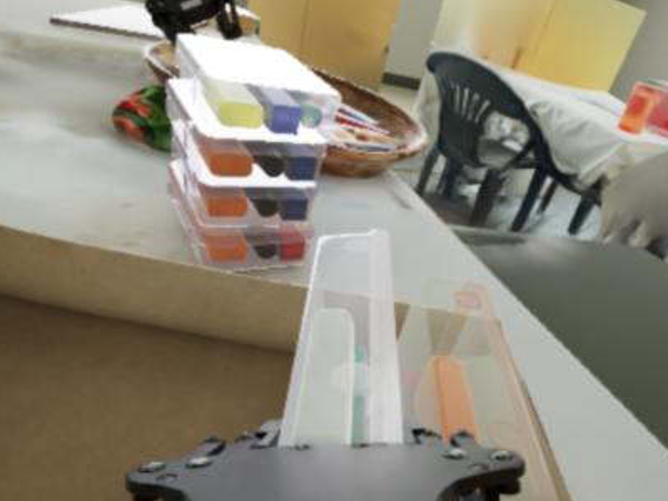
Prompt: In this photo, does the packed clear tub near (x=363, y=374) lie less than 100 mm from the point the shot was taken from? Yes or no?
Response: no

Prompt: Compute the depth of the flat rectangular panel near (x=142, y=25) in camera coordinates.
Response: 1145 mm

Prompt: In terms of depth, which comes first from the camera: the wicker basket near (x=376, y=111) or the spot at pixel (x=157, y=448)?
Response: the spot at pixel (x=157, y=448)

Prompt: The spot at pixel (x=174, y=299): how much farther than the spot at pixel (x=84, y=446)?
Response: 78 mm

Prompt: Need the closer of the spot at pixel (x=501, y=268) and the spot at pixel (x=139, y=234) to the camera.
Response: the spot at pixel (x=139, y=234)

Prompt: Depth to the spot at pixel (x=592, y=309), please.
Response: 632 mm

